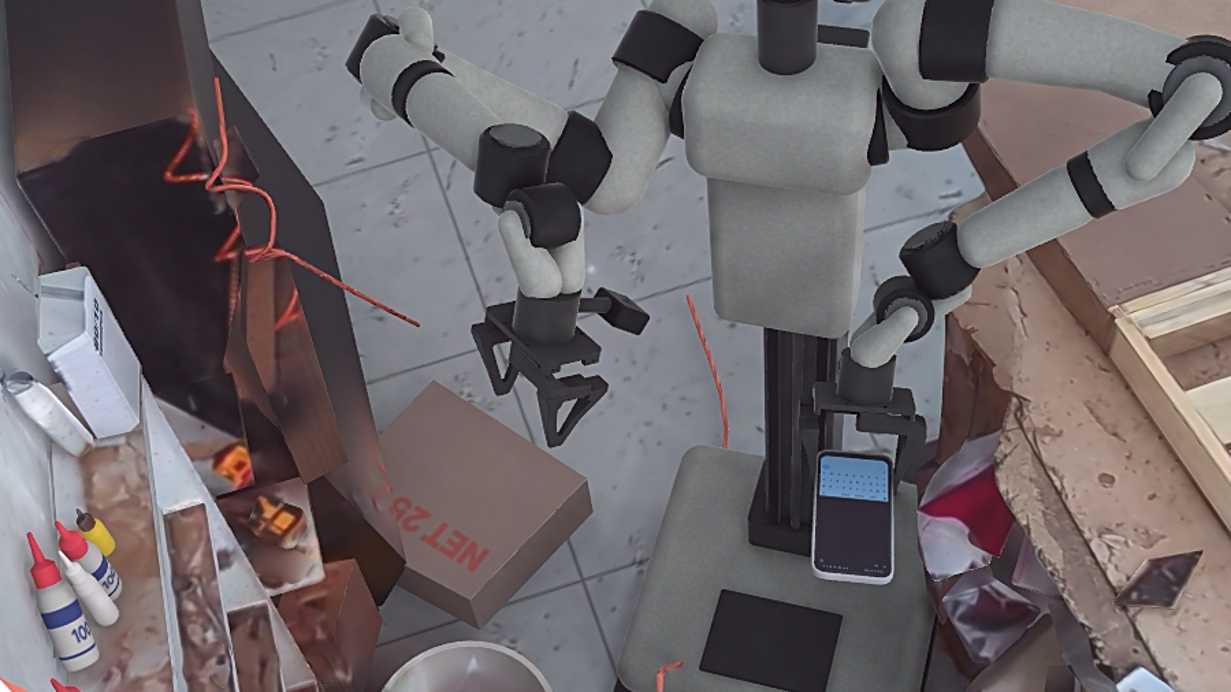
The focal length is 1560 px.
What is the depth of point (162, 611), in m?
1.64
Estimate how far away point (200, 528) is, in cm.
204.4
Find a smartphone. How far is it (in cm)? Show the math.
Location: (862, 493)
Edges: (812, 516), (893, 516)
Size in pixels = 893 - 812 = 81 px
True size ≈ 8.4 cm
Distance = focal length × true size / size in pixels = 1560 × 8.4 / 81 = 161.8 cm
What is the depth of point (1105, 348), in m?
1.81
